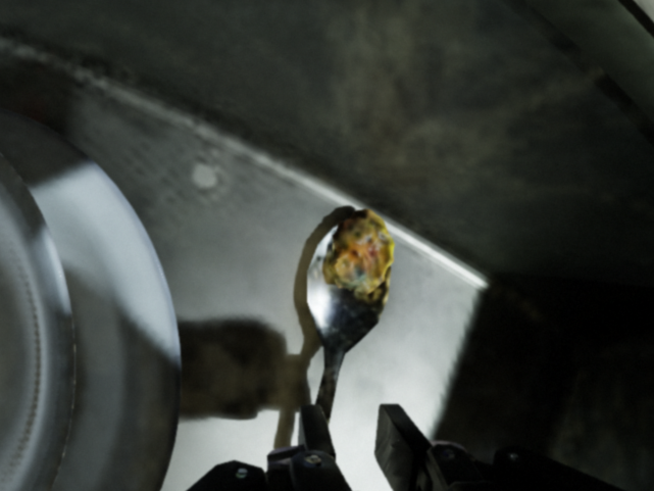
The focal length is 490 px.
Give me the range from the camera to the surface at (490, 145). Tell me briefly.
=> 6.2 inches.
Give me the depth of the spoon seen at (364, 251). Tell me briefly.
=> Close to 8.0 inches.
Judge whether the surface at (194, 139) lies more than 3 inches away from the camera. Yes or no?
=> yes
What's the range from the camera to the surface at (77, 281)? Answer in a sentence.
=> The surface at (77, 281) sits about 6.0 inches away.
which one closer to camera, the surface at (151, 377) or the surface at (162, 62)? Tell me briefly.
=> Looks like the surface at (151, 377).
